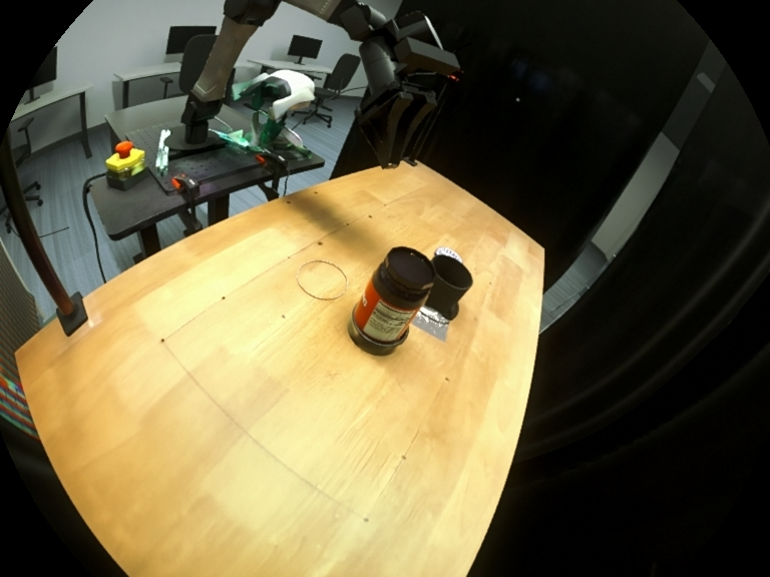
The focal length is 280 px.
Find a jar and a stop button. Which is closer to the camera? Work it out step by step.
Jar: at (394, 291), depth ≈ 29.7 cm
Stop button: at (122, 176), depth ≈ 36.9 cm
Comparison: 29.7 < 36.9
Closer to the camera: jar
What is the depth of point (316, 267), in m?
0.435
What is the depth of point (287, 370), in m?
0.309
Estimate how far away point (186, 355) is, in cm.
26.6
